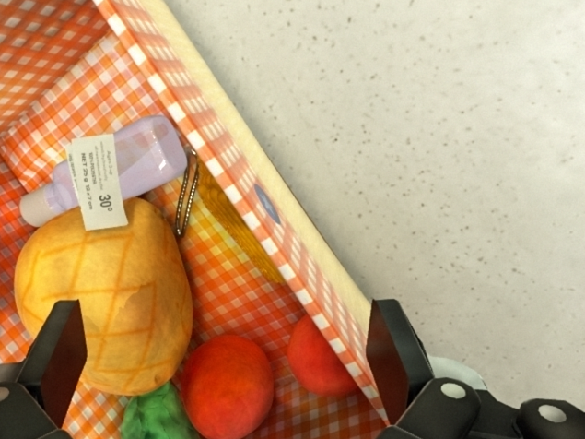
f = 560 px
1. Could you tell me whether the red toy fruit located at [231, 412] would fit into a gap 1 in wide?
No
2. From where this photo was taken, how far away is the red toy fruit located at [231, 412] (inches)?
The red toy fruit located at [231, 412] sits about 10.7 in away.
